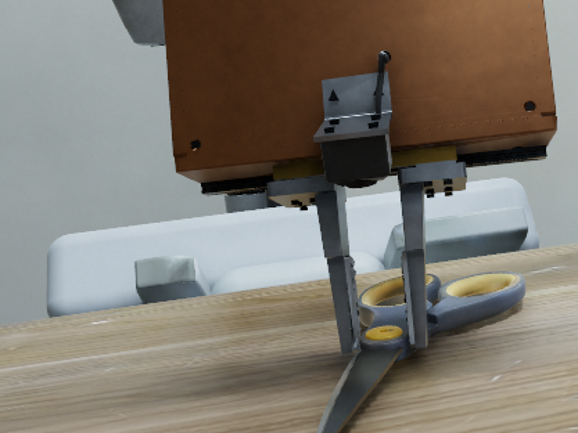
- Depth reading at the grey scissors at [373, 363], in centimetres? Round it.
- 29 centimeters
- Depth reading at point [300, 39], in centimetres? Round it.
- 31 centimeters
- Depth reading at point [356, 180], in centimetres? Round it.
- 28 centimeters
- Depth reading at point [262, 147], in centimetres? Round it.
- 31 centimeters
